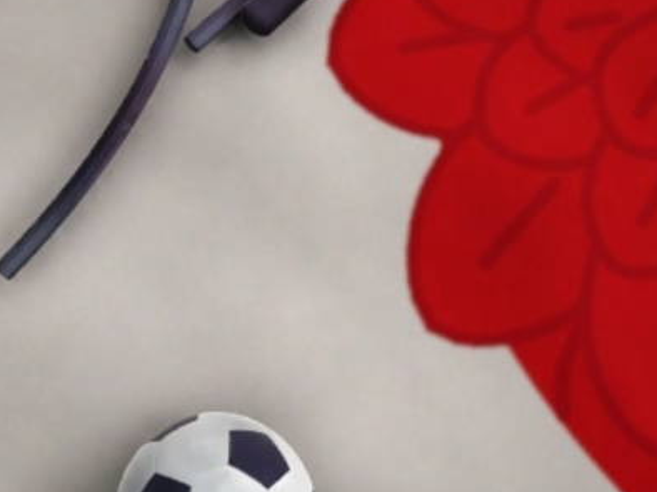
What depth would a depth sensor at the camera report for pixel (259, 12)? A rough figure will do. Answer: 14 centimetres
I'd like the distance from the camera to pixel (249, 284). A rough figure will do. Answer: 15 centimetres
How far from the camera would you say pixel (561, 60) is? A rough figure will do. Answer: 16 centimetres
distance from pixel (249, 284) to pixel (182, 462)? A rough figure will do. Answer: 4 centimetres
